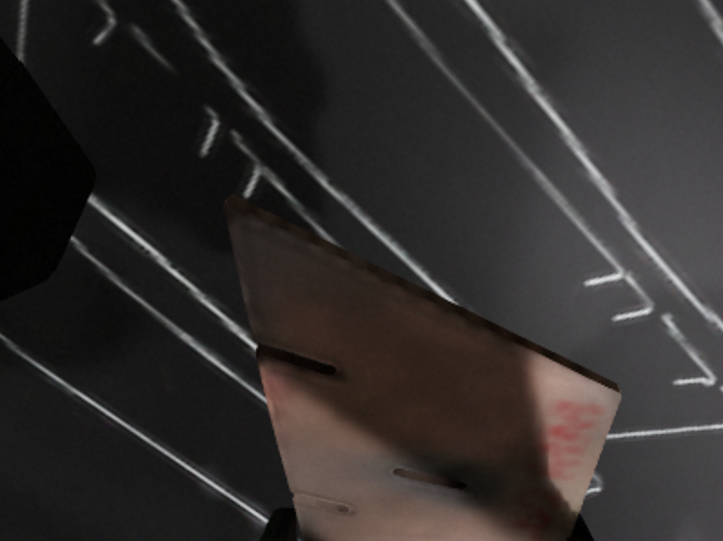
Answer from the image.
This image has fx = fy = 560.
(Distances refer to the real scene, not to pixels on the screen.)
Question: Kindly provide the distance between the point at [493, 291] and the point at [662, 40].
Answer: ~82 millimeters

Question: How far would I have to move to get from the point at [171, 133] to the point at [678, 351] in a straight line?
Answer: ~161 millimeters

Question: Are the camera and the point at [678, 351] separated by more than 260 millimeters? Write 1 for yes and 0 for no.
Answer: 0

Question: How much more depth does the point at [493, 291] have than the point at [662, 40]?
Answer: ~44 millimeters

Question: In this picture, how far from the camera is the point at [449, 249]?
Answer: ~158 millimeters

Question: How far does the point at [533, 400] lie from the point of view of this shot?
Answer: ~67 millimeters

Question: please estimate depth for the point at [171, 133]
Answer: ~147 millimeters

